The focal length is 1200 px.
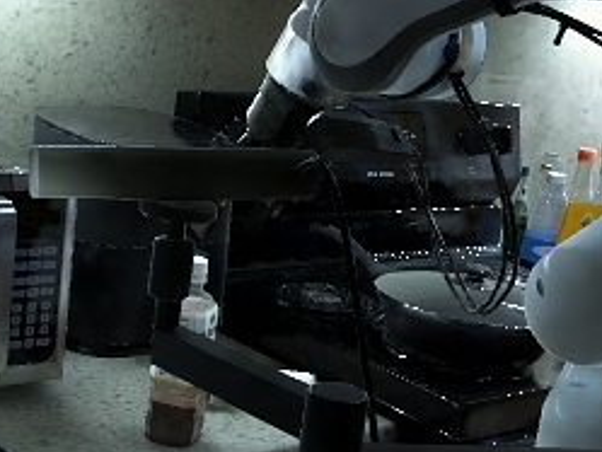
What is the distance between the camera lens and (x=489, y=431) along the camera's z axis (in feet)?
4.876

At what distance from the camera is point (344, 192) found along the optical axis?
2016mm

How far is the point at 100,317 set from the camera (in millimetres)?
1588

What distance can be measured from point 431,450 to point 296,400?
8.2cm

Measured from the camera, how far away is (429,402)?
4.848 ft

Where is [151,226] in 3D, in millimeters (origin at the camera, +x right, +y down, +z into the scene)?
(-200, 0, 1587)

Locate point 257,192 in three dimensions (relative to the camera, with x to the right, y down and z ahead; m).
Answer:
(-0.027, -0.020, 0.727)

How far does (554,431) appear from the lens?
3.302 ft

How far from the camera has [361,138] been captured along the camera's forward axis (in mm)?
1105

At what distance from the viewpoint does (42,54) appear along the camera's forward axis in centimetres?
174.2

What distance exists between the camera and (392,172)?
2077 millimetres

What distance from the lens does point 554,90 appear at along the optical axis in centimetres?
254.7

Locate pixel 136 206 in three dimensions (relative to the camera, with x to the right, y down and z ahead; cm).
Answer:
(-21.7, -2.5, 157.0)
